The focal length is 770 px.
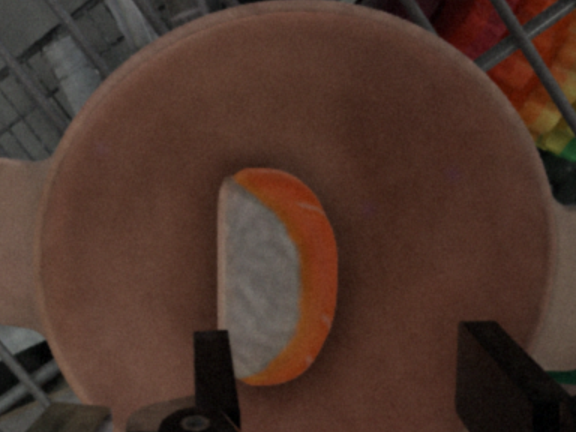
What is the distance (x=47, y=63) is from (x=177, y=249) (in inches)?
22.32

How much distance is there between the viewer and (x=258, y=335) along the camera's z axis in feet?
0.670

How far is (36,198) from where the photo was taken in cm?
16.8

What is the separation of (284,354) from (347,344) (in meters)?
0.031

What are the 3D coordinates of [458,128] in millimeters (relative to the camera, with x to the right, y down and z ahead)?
(42, -22, 203)

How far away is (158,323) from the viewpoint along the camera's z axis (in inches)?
8.74

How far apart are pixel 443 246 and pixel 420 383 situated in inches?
1.52

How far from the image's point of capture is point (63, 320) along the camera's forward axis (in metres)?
0.183

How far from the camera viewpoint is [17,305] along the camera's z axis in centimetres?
17.4

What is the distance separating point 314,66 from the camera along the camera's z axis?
0.688 ft

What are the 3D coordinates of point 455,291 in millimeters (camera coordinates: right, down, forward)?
(45, 21, 218)

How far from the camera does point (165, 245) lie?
0.741 feet

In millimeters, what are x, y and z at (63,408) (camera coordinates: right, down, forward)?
(-34, 29, 114)

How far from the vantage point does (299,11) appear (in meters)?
0.165

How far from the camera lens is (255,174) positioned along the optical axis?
0.203 m
